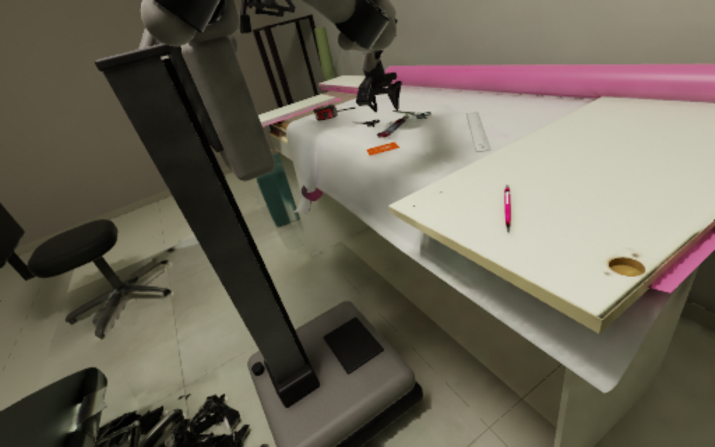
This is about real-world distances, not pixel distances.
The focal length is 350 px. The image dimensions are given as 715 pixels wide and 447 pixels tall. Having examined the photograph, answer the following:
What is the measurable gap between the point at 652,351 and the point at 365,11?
112.8 cm

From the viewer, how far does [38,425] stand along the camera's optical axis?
915 mm

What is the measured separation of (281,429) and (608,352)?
937 mm

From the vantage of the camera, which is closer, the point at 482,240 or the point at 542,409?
the point at 482,240

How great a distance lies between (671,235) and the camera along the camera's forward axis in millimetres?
439

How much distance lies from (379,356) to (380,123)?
2.618 ft

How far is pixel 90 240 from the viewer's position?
187.8cm

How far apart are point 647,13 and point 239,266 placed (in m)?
1.355

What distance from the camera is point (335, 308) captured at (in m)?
1.433

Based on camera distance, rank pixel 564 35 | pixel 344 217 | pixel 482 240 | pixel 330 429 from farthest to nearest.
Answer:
pixel 344 217, pixel 564 35, pixel 330 429, pixel 482 240

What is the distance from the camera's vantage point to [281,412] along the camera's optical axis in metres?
1.097

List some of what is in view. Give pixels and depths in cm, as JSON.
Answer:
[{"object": "pink roll", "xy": [634, 81], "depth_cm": 82.8}, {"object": "black debris", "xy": [210, 409], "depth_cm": 132.0}, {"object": "large white panel", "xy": [594, 185], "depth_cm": 57.2}]

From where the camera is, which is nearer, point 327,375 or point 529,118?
point 529,118

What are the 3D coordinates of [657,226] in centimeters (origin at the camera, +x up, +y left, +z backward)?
(-0.5, -39.4, -45.7)

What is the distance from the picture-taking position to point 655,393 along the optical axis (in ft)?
3.605

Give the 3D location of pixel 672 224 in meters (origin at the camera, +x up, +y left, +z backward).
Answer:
(-0.001, -0.412, -0.455)

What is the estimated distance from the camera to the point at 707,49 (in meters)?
0.941

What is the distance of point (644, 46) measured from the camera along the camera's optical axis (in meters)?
1.053
